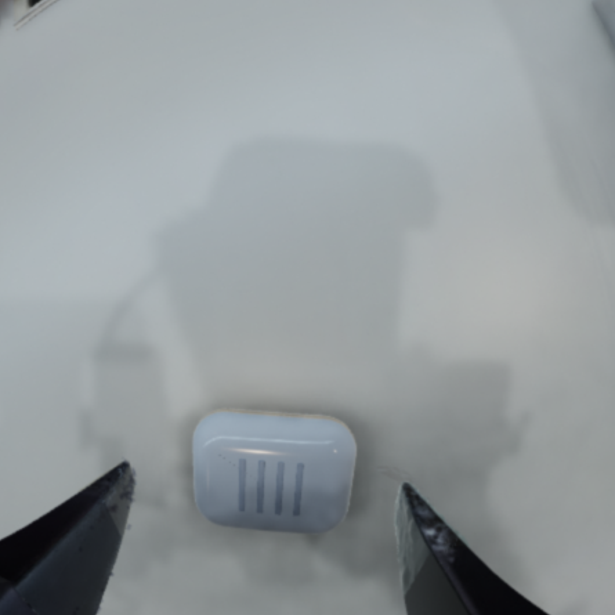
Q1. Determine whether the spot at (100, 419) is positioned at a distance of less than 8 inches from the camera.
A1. Yes.

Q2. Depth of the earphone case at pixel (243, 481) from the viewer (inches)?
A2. 4.1

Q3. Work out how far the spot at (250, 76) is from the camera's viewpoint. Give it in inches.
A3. 4.9

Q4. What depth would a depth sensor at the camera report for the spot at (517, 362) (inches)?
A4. 5.0

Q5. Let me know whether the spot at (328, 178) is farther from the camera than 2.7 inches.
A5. Yes.

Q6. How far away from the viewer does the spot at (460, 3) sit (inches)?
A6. 4.9

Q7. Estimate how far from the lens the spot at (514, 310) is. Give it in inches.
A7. 5.0

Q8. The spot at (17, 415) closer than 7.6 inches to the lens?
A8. Yes.

